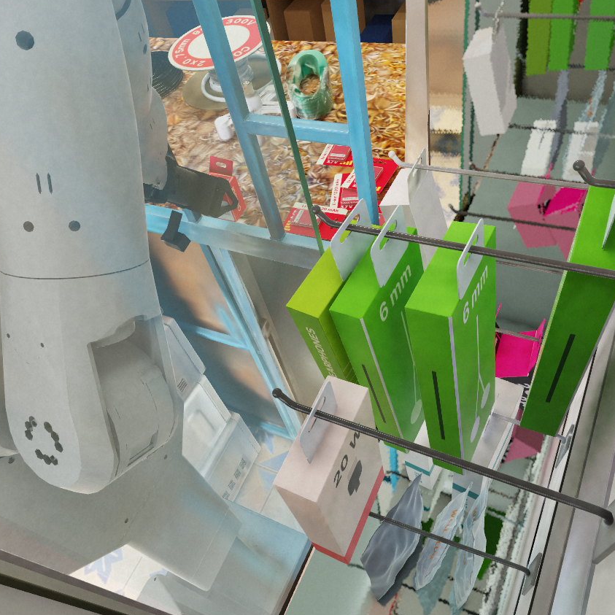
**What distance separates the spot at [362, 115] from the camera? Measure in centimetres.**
68.6 cm.

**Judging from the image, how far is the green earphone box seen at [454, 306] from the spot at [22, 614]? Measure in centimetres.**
25.5 cm.

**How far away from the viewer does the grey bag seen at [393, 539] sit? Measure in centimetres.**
53.7 cm.

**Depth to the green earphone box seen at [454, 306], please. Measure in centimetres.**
30.2 cm.

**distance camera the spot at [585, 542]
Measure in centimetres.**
31.0 cm.

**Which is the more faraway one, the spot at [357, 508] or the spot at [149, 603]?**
The spot at [149, 603].

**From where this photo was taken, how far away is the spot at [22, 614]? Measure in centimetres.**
20.6 cm.

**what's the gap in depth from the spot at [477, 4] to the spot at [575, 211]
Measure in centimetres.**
12.2 cm.

